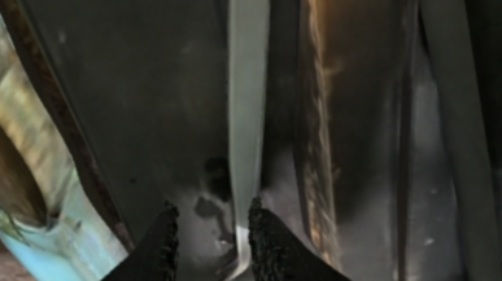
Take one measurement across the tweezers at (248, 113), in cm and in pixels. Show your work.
Actual span ~ 1.0 cm
Endpoints: (226, 112), (264, 114)
Apparent span = sqrt((264 - 226)**2 + (114 - 112)**2) = 38 px
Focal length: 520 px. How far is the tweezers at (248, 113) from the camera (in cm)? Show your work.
Distance = focal length * actual span / apparent span = 520 * 1.0 / 38 = 13.7 cm
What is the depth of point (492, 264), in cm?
11.7
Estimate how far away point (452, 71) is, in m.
0.095
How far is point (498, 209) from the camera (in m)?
0.098
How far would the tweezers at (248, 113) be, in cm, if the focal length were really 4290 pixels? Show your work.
Distance = focal length * actual span / apparent span = 4290 * 1.0 / 38 = 112.9 cm
